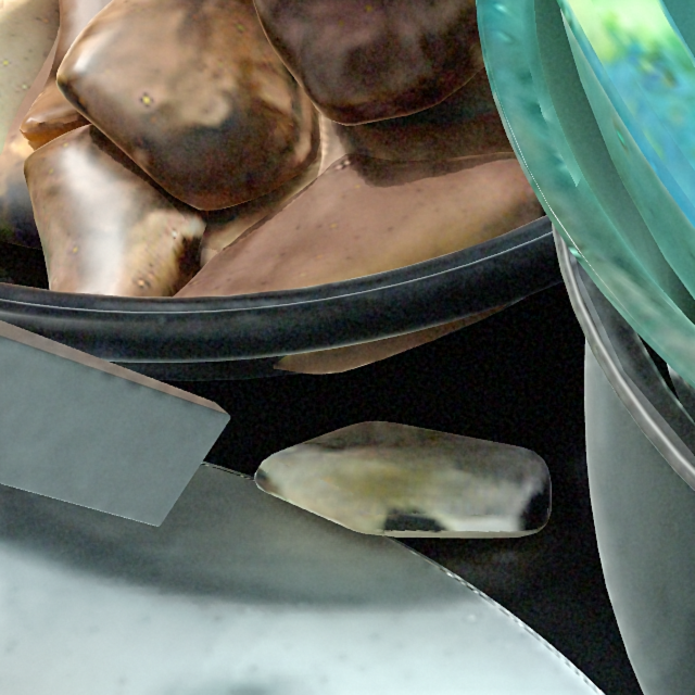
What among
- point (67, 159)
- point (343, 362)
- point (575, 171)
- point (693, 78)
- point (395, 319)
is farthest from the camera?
point (67, 159)

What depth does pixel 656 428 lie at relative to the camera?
0.413 metres

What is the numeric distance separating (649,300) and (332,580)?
0.182 meters

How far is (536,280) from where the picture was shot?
525mm

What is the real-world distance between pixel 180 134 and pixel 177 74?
0.014m

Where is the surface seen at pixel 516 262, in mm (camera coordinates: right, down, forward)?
(33, -17, 523)

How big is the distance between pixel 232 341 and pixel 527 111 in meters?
0.130

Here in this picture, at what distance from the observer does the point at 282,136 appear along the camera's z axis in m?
0.589

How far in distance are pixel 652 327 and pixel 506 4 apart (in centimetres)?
7.0

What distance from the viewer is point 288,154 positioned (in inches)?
23.25

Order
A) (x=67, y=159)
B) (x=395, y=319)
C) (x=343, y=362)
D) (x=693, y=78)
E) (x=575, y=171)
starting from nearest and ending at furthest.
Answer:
(x=693, y=78) → (x=575, y=171) → (x=395, y=319) → (x=343, y=362) → (x=67, y=159)

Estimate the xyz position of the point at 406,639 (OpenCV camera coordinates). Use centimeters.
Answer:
(1.2, 5.8, 53.2)

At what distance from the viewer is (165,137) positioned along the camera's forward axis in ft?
1.901

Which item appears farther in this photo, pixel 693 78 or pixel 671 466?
pixel 671 466

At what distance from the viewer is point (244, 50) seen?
59.1cm

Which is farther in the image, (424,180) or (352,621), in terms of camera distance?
(424,180)

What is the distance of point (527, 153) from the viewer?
392mm

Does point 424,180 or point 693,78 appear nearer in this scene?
point 693,78

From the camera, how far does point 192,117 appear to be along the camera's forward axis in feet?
1.908

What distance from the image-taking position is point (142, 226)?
0.581 metres

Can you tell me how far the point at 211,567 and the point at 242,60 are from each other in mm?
117

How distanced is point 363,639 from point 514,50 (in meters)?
0.163

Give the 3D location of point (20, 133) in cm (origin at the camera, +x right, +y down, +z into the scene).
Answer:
(-7.5, -4.9, 60.8)
